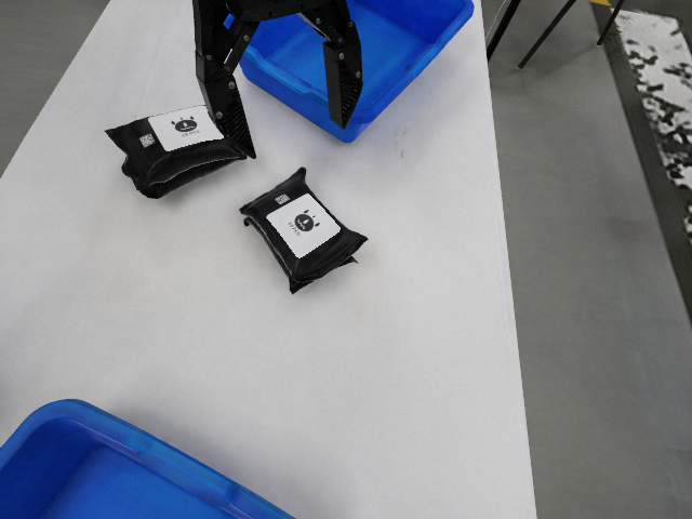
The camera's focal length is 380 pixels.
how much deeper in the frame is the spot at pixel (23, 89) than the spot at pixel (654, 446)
around 23.4 centimeters
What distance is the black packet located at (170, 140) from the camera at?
around 40.2 centimeters
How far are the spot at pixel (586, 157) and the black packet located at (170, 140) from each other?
around 176.6 centimeters
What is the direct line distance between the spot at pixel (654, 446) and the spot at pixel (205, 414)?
around 140.5 centimeters
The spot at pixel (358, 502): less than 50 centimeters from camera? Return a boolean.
true
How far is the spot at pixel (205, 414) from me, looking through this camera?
around 36.3 centimeters
